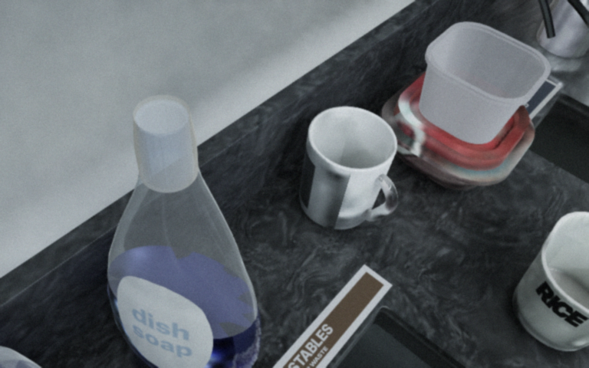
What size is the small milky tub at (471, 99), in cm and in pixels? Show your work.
True size ≈ 12.1 cm
Edge pixels: (447, 131), (504, 33)
Apparent size = √((504 - 447)² + (131 - 33)²) = 113 px
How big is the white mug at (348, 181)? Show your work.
True size ≈ 12.0 cm
Edge pixels: (348, 106), (348, 228)
Apparent size = 228 - 106 = 122 px
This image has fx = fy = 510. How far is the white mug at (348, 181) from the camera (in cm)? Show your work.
Distance = focal length · true size / apparent size = 510 · 12.0 / 122 = 50.2 cm
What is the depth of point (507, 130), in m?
0.549
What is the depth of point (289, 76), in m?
0.486
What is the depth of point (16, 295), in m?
0.333
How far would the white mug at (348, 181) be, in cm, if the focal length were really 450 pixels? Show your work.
Distance = focal length · true size / apparent size = 450 · 12.0 / 122 = 44.3 cm
